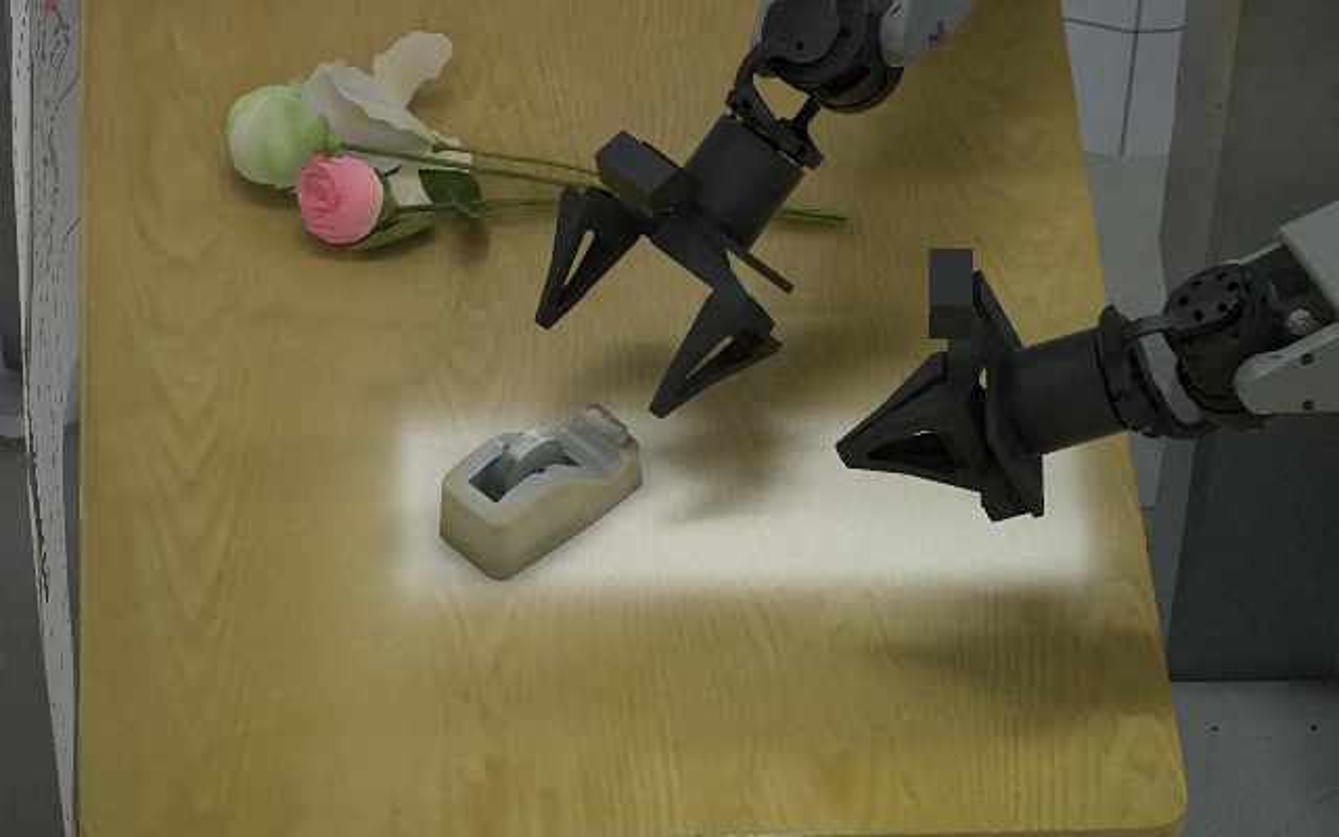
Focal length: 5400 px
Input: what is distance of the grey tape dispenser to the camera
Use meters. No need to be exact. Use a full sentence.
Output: In camera coordinates, the grey tape dispenser has a depth of 2.9 metres.
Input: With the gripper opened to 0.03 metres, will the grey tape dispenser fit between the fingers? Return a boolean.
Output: false
